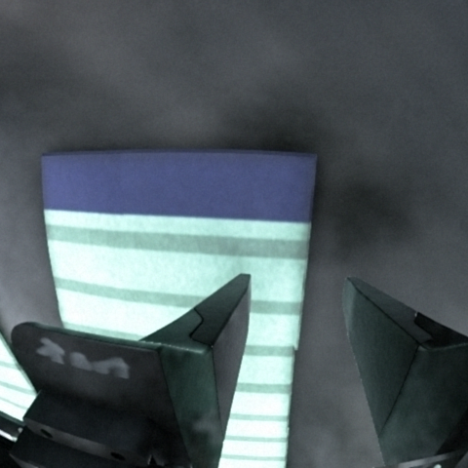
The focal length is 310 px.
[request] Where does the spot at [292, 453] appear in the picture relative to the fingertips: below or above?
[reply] Below
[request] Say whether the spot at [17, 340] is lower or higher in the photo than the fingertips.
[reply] Lower
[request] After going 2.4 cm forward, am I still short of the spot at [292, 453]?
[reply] No
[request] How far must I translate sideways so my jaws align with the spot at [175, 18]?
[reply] Left by 44 mm
